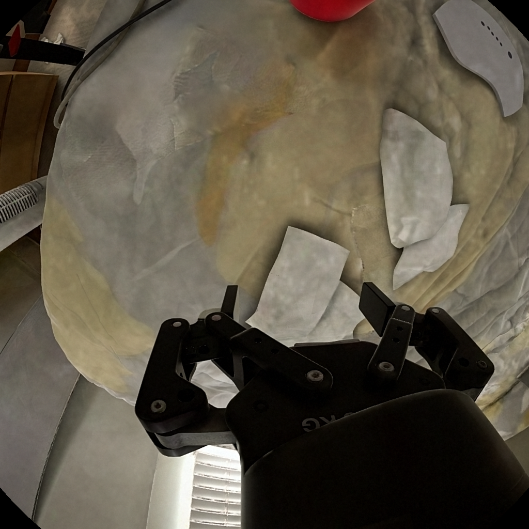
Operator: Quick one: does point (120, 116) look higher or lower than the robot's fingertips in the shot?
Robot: In the shot, point (120, 116) appears higher than the robot's fingertips.
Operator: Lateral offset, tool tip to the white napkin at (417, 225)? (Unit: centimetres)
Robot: 11.4 cm right to line up with the white napkin at (417, 225).
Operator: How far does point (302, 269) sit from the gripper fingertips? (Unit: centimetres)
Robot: Estimated at 4.1 cm.
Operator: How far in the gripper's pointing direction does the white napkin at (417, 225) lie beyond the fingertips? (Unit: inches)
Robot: 0.9 in in the pointing direction.
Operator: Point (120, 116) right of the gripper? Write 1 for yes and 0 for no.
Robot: 0
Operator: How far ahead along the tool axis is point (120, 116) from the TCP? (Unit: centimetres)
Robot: Looks like 4.4 cm.
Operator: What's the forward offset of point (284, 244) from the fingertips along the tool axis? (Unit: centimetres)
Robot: About 4.9 cm, forward only.
